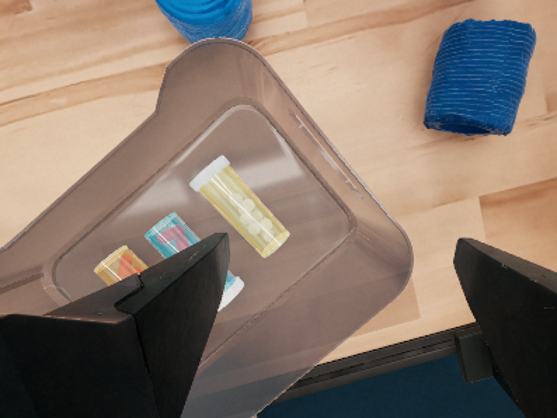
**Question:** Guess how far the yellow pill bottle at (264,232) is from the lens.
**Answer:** 20.6 cm.

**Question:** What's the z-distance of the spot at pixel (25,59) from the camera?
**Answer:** 22.0 cm.

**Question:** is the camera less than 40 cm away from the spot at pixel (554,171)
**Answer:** Yep.

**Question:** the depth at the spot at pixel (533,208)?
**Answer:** 22.7 cm.

